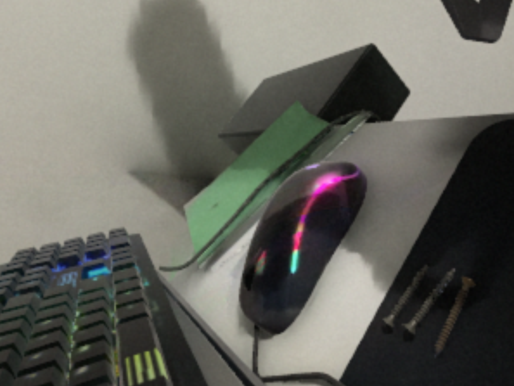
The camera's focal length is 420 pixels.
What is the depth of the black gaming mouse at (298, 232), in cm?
29.2
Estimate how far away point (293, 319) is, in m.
0.266
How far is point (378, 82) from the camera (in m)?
0.518
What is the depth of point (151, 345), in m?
0.182
